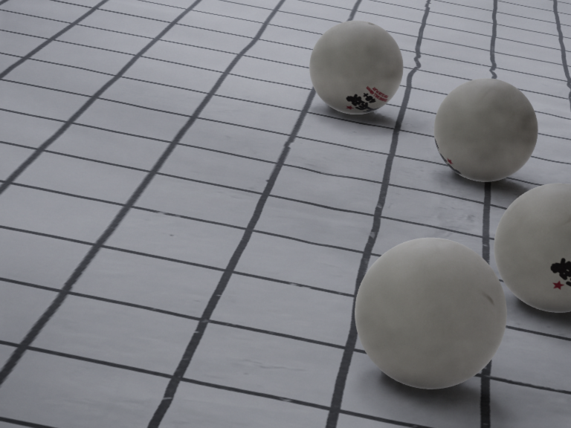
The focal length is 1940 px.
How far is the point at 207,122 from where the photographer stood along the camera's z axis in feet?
2.477

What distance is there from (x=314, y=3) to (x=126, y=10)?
0.155 metres

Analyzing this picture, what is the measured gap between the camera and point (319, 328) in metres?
0.538

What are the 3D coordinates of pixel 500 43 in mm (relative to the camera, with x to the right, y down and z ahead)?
(118, -93, 1058)

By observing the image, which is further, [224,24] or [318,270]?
[224,24]

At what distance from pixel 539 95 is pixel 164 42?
0.183 meters

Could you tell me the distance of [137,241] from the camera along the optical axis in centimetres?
58.7

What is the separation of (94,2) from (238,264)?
40.6 cm

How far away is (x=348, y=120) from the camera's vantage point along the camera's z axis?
803 mm

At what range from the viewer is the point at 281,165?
2.328ft

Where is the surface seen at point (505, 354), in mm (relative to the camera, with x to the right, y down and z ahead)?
(62, 39, 545)

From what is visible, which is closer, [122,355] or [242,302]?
[122,355]

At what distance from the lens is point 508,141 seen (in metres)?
0.720

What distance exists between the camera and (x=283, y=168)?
0.706m

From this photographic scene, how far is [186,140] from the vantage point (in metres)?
0.720

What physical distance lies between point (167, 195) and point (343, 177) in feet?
0.296

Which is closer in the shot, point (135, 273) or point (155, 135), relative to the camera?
point (135, 273)
